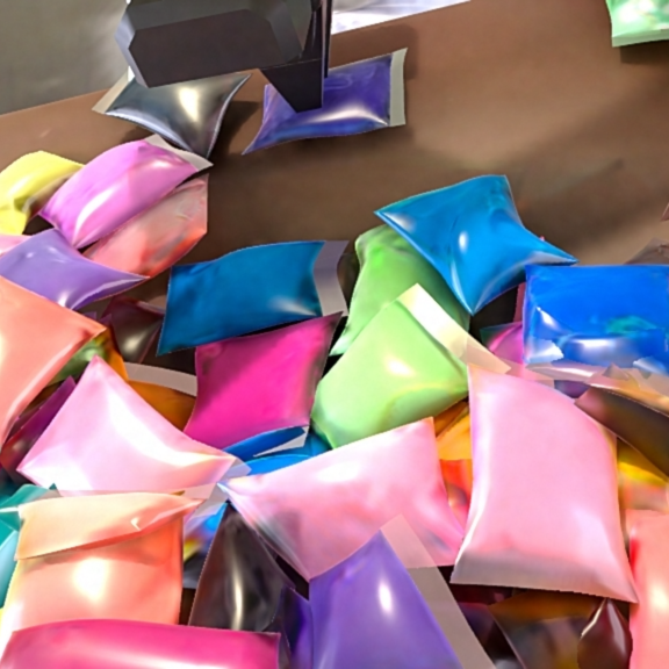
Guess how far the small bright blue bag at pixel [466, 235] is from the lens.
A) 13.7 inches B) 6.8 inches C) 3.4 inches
A)
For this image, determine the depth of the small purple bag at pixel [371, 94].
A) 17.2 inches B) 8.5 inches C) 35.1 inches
A)
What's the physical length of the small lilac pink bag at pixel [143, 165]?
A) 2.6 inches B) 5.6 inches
A)
